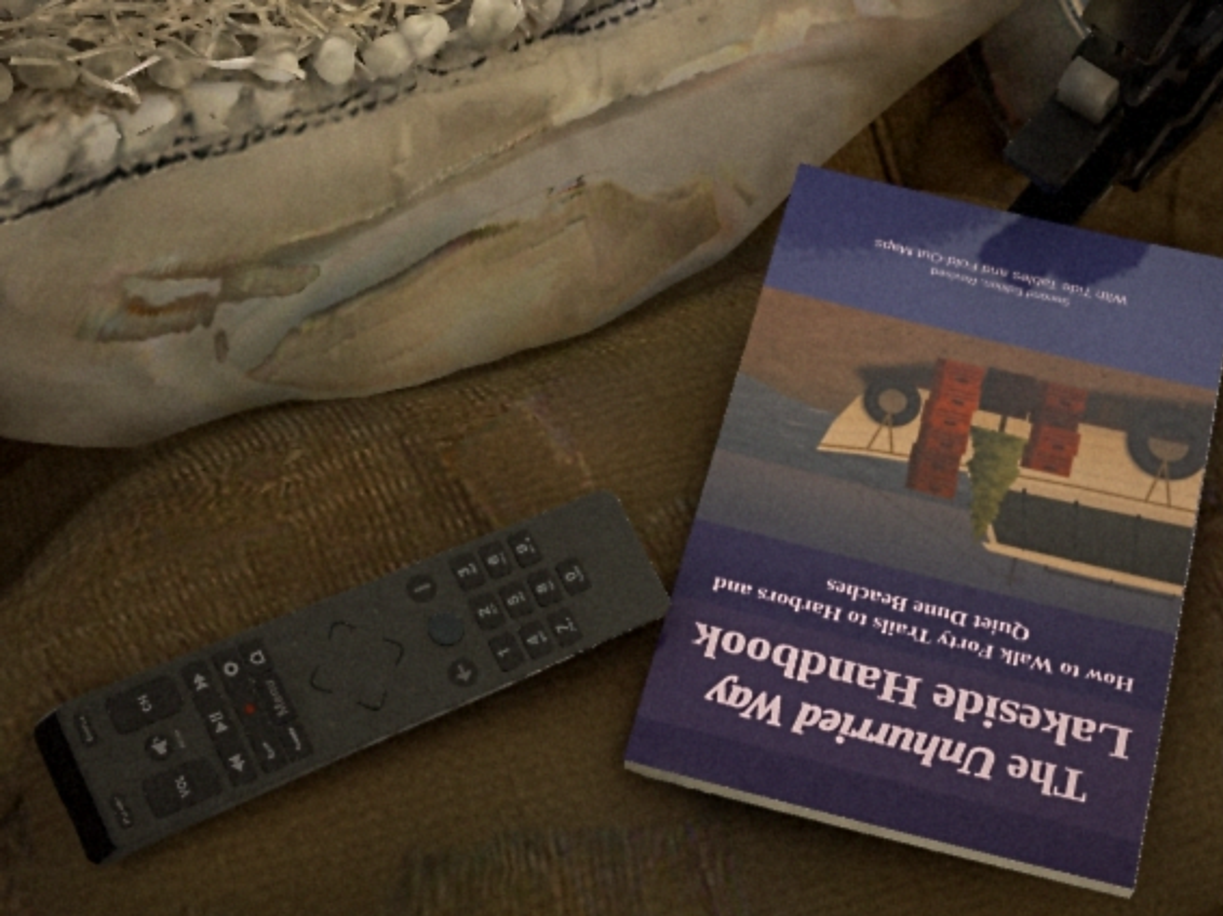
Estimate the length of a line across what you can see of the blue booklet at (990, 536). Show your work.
Physical size: about 15.2 cm
Opposite edges: (708, 472), (1186, 581)
Apparent size = sqrt((1186 - 708)^2 + (581 - 472)^2) = 490 px
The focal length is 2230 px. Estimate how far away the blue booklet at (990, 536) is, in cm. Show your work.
Depth = focal length * physical size / apparent size = 2230 * 15.2 / 490 = 69.2 cm
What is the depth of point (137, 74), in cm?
69.1
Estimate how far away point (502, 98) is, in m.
0.734
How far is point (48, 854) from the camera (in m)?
0.611
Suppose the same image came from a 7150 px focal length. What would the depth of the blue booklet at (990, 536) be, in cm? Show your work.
Depth = focal length * physical size / apparent size = 7150 * 15.2 / 490 = 221.8 cm
